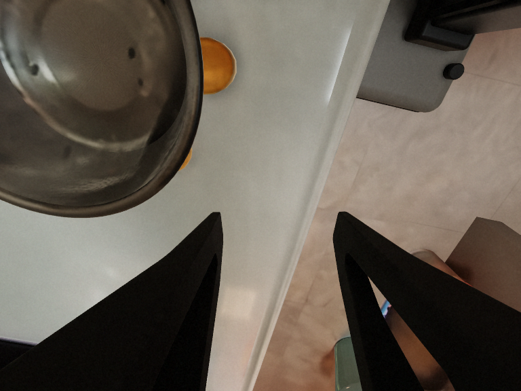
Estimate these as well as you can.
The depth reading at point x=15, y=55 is 18.0 cm.
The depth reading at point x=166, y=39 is 17.5 cm.
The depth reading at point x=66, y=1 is 16.9 cm.
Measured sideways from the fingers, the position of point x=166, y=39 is 7.0 cm left.
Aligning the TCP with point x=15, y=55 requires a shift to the left.
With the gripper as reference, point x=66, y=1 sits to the left.
